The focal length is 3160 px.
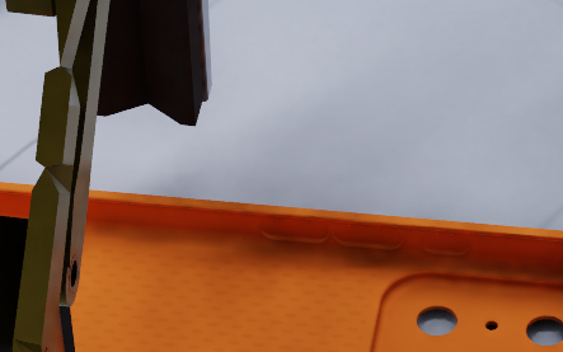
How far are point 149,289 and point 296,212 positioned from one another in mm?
31

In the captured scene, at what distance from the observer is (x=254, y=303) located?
0.587 meters

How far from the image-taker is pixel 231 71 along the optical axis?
25.13 inches

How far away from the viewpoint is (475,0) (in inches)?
25.67

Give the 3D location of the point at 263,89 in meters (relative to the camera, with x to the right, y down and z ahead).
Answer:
(-0.004, -0.017, 0.634)

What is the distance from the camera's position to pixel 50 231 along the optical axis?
17.71 inches

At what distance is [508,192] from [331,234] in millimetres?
40

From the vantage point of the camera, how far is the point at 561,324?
587mm

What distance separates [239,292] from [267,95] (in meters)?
0.058

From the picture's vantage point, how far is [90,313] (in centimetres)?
58.7

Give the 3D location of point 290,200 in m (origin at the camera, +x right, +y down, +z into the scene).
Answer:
(0.002, 0.005, 0.612)

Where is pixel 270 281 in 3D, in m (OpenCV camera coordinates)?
(-0.002, 0.020, 0.590)

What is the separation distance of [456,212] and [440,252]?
19 millimetres

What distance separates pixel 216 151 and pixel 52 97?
173 mm

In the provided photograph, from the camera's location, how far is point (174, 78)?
0.583 meters

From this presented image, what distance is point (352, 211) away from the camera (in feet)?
1.998

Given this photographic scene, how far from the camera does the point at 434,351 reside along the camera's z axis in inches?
22.80

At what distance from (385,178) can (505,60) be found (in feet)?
0.137
